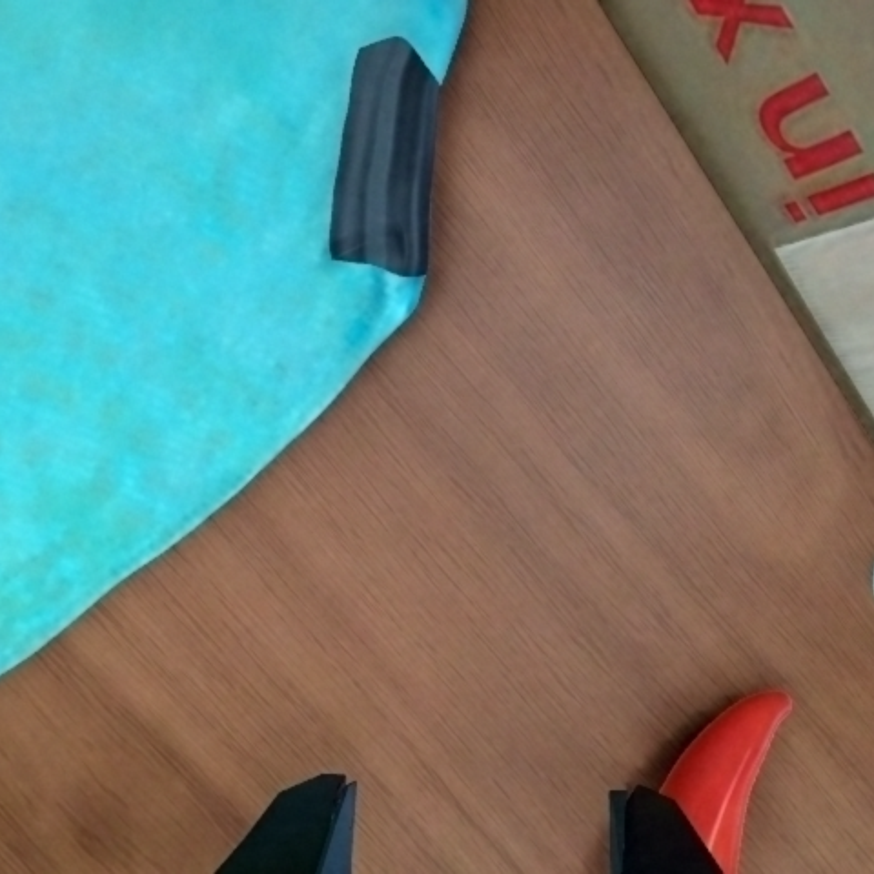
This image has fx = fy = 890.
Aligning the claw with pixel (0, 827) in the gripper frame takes 106 mm to the left and 30 mm down.
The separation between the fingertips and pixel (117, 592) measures 100 mm.
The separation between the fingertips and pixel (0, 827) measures 116 mm.
